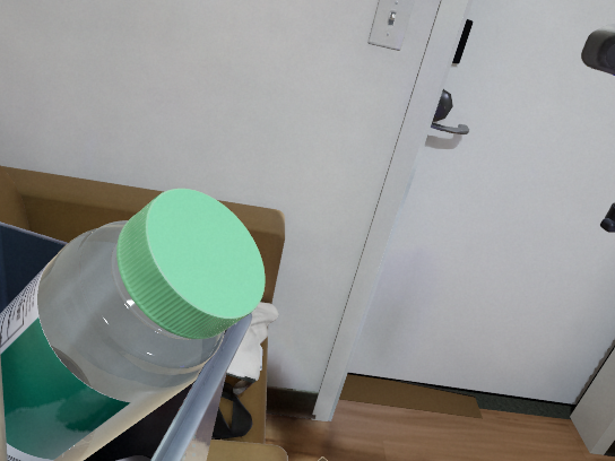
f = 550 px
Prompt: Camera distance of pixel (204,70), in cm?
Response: Pixel (204,70) sits about 113.5 cm away.

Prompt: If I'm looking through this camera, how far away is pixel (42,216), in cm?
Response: Approximately 116.0 cm.

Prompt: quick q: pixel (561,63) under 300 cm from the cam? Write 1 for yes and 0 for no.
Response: 1

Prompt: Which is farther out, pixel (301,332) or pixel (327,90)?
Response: Pixel (301,332) is farther.

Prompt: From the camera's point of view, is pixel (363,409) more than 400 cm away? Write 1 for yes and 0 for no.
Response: 0

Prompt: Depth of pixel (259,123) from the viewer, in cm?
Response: It's about 119.5 cm away.

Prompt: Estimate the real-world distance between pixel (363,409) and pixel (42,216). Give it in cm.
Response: Somewhere around 111.8 cm.

